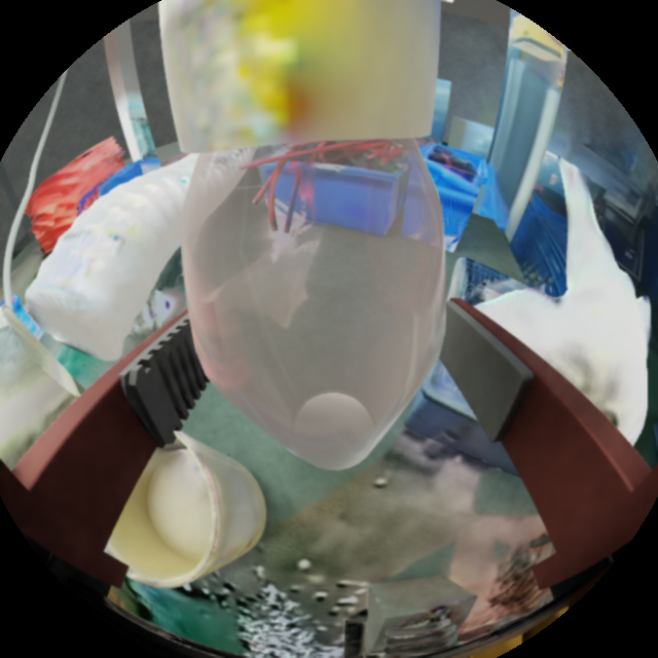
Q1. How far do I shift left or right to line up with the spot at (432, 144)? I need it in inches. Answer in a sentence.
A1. Seen from the wrist camera, the spot at (432, 144) is offset from the fingertips by 5.6 in right.

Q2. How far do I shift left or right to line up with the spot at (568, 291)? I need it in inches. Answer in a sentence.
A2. Seen from the wrist camera, the spot at (568, 291) is offset from the fingertips by 4.3 in right.

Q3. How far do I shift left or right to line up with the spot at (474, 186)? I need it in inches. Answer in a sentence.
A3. Seen from the wrist camera, the spot at (474, 186) is offset from the fingertips by 5.6 in right.

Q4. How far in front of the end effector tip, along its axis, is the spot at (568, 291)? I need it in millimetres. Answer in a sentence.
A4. Counting only the direction the gripper points, the spot at (568, 291) is ahead of the jaw tips by 11 mm.

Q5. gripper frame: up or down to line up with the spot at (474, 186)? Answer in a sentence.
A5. In the gripper's own frame, pointing straight at the spot at (474, 186) requires the gripper to move up.

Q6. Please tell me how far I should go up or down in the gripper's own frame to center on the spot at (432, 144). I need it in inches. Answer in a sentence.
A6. The up/down move of the end effector in its own frame that lines it up with the spot at (432, 144) is 5.9 in up.

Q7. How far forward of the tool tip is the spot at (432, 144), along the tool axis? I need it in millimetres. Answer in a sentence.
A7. In the gripper's forward direction, the gap from the tips to the spot at (432, 144) measures 284 mm.

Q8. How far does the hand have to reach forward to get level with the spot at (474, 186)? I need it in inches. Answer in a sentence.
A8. In the gripper's forward direction, the gap from the tips to the spot at (474, 186) measures 6.6 in.

